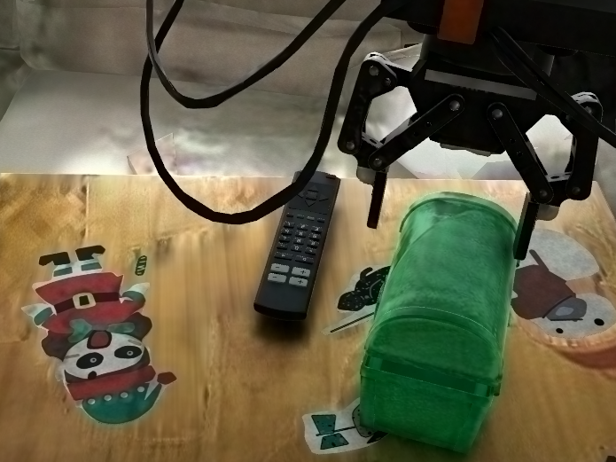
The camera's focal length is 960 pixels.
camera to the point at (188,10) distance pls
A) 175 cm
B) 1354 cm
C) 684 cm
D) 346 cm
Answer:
A)
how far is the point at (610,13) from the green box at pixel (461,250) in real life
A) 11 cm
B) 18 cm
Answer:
B)
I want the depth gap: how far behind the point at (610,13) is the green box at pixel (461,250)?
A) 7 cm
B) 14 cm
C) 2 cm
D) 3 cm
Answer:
B)
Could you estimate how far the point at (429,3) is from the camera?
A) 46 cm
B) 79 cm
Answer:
A)
